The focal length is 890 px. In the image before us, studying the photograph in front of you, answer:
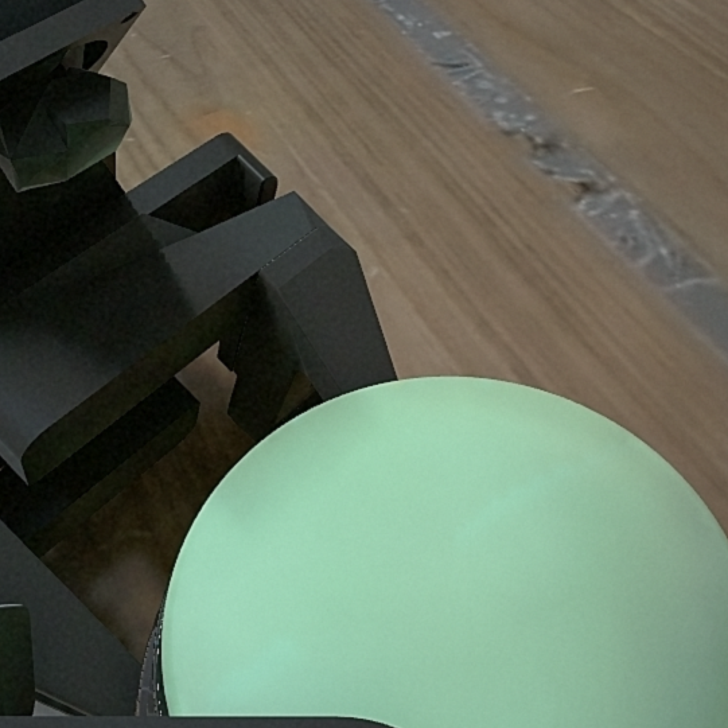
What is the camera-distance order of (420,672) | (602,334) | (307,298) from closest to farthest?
1. (420,672)
2. (307,298)
3. (602,334)

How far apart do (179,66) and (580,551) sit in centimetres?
28.8

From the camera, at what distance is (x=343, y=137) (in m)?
0.31

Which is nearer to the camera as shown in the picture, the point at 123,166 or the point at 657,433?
the point at 657,433

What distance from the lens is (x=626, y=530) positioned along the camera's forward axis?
0.363 ft

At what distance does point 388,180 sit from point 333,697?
0.719 ft

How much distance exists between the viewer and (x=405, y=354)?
24.5 centimetres

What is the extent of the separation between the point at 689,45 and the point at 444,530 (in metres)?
0.29

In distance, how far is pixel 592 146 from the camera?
30.2cm

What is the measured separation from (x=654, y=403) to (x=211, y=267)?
0.416ft

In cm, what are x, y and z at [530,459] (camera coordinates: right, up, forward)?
(2.2, -1.3, 11.8)

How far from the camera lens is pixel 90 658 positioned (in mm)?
138

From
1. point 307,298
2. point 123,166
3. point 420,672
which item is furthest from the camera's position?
point 123,166

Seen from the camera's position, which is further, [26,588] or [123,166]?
[123,166]

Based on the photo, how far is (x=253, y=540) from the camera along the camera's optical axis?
112mm

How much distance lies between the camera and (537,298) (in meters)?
0.26

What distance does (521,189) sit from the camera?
0.29 meters

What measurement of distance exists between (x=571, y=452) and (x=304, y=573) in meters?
0.04

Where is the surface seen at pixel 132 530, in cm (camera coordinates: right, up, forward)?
(-5.5, -4.0, 21.3)

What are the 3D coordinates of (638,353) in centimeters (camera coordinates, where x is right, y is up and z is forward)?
(7.5, 0.3, 24.2)

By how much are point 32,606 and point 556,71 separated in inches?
10.70

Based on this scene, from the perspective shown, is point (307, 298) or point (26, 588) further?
point (307, 298)

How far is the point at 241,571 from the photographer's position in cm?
10.9
